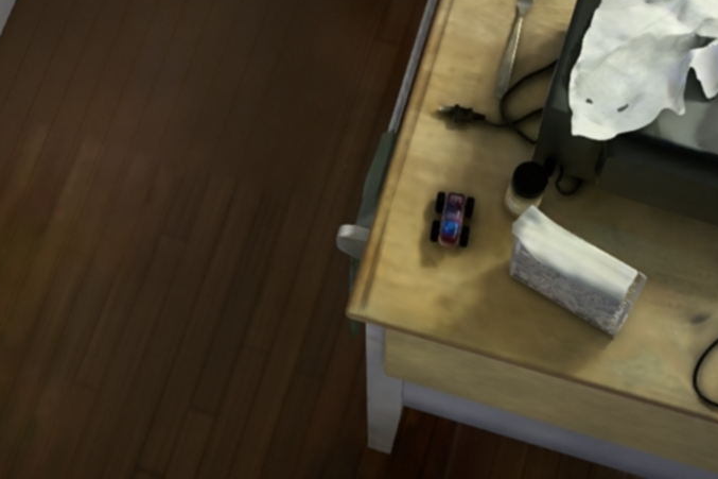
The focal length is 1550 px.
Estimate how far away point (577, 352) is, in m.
2.013
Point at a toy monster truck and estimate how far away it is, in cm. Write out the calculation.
Pixel: (454, 206)
Endpoints: (447, 246), (456, 192)
Size in the image = √((456 - 447)² + (246 - 192)²) = 55 px
Physical size ≈ 7.4 cm
Distance from the camera = focal length × physical size / size in the image = 1550 × 7.4 / 55 = 208.5 cm
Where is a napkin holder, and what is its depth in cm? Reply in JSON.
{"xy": [587, 296], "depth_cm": 194.9}
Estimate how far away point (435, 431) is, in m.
2.872
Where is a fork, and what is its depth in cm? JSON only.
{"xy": [506, 66], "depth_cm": 218.5}
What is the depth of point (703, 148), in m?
1.897
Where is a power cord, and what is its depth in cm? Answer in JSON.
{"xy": [467, 116], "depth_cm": 214.2}
